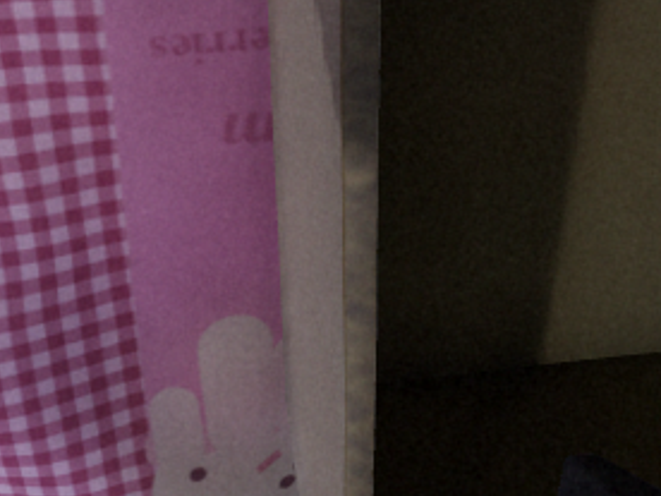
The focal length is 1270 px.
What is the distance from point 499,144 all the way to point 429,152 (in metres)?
0.017

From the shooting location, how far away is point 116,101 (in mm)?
288

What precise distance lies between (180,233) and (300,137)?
0.088 metres

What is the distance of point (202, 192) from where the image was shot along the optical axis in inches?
12.11

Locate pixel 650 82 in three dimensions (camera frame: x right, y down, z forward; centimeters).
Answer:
(7.5, -3.9, 30.4)

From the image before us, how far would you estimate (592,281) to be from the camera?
34.3cm

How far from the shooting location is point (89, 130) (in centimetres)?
29.2

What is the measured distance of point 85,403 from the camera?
1.100 feet

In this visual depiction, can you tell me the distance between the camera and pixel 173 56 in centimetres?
28.2

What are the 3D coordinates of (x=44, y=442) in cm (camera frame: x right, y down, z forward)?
(-7.6, 5.2, 33.7)

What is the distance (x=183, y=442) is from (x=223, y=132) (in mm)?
96

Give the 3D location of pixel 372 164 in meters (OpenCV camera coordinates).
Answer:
(0.006, -0.012, 0.175)

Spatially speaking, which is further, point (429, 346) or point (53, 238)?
point (429, 346)

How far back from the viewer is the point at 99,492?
1.150 feet

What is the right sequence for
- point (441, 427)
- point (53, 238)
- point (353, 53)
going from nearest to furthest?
point (353, 53) → point (53, 238) → point (441, 427)

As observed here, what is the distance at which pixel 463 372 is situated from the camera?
14.14 inches

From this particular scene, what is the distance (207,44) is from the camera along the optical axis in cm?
28.1

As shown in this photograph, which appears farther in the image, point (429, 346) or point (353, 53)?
point (429, 346)

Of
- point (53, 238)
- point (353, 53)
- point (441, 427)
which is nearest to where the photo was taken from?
point (353, 53)

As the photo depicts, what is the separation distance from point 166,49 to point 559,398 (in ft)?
0.487

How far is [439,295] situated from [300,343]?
0.067 meters

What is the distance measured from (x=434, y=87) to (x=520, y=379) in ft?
0.328
